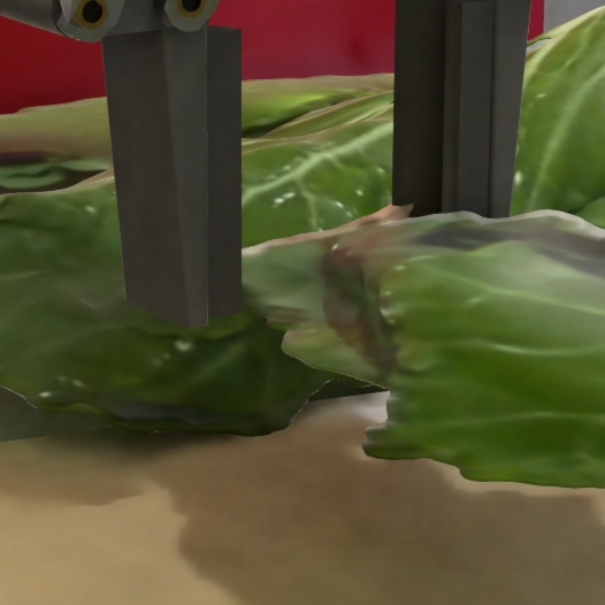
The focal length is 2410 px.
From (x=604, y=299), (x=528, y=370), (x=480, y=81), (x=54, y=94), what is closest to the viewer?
(x=528, y=370)

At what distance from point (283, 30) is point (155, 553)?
0.34 meters

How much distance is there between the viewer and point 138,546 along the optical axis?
1.444 ft

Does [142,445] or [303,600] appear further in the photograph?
[142,445]

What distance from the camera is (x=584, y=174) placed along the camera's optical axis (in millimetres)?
614

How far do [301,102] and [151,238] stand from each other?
0.770ft

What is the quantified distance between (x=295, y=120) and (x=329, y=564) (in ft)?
0.82

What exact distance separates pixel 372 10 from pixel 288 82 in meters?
0.06

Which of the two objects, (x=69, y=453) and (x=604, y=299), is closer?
(x=604, y=299)

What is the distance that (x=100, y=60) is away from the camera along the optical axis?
71.9 centimetres

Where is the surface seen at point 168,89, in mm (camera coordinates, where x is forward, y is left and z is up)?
(427, 24, 38)

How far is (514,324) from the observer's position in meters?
0.39

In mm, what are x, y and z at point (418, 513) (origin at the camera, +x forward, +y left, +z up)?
(460, -22, -40)

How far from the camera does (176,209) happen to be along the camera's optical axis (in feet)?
1.43

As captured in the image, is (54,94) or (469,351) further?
(54,94)

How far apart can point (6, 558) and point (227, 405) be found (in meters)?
0.09

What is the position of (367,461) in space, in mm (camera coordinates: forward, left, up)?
(487, -13, -32)

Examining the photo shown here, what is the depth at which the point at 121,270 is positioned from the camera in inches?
21.17

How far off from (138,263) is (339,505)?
61mm

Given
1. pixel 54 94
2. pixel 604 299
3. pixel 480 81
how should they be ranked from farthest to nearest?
pixel 54 94 → pixel 480 81 → pixel 604 299

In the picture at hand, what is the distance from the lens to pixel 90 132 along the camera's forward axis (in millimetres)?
656

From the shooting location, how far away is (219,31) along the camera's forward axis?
0.43 m

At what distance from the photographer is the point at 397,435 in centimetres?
37.6
